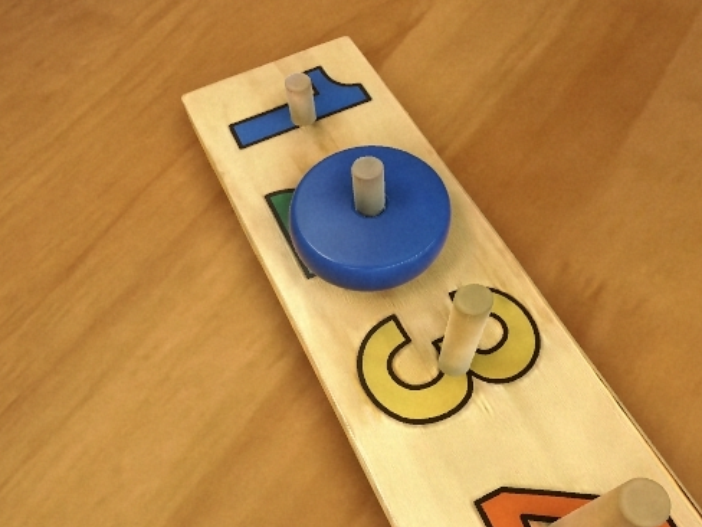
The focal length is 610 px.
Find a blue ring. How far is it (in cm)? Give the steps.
Pixel: (343, 242)
Opposite edges: (289, 218), (451, 218)
Apparent span = 451 - 289 = 162 px
True span: about 3.7 cm
Distance = focal length * true span / apparent span = 610 * 3.7 / 162 = 13.9 cm
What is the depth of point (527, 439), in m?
0.126
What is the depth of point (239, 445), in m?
0.140
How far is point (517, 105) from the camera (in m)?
0.184
